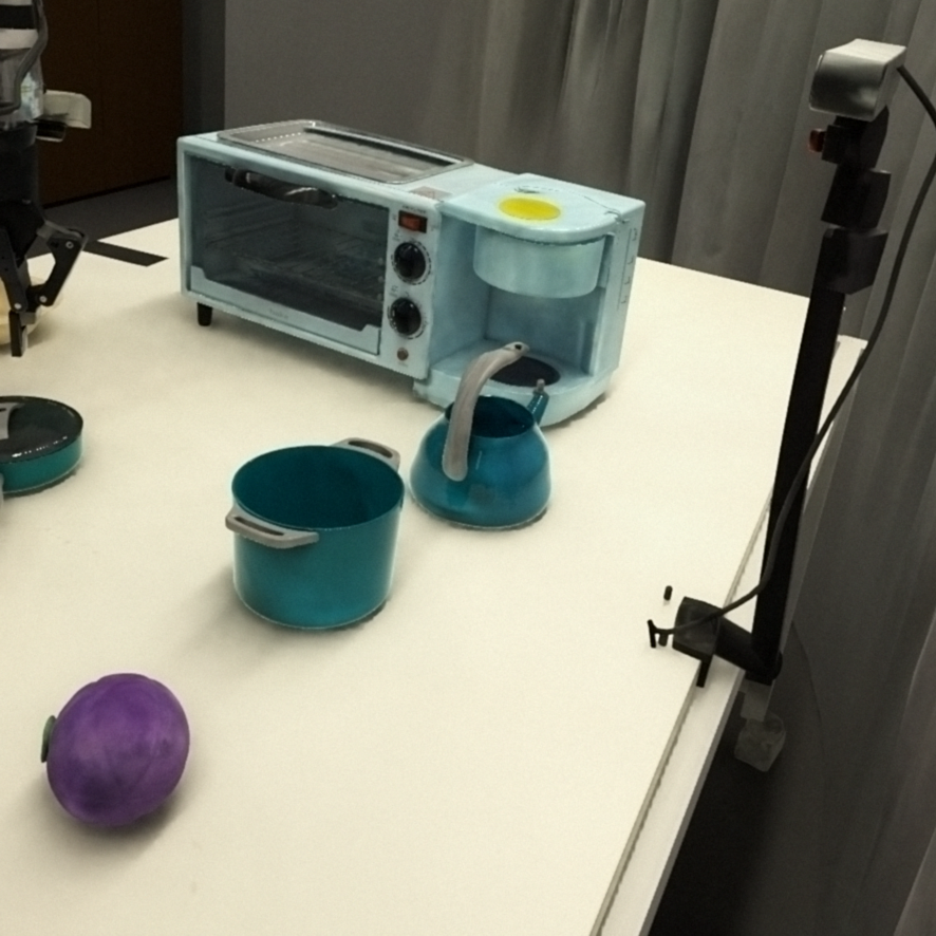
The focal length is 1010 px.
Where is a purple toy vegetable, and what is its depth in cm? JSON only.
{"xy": [91, 756], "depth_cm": 48.0}
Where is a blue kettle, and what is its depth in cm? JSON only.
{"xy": [485, 480], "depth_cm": 79.5}
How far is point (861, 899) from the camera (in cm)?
98.0
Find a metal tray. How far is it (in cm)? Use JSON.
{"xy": [339, 150], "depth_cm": 109.3}
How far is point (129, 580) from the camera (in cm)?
69.2
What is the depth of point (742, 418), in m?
1.080
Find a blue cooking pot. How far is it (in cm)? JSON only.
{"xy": [340, 547], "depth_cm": 64.1}
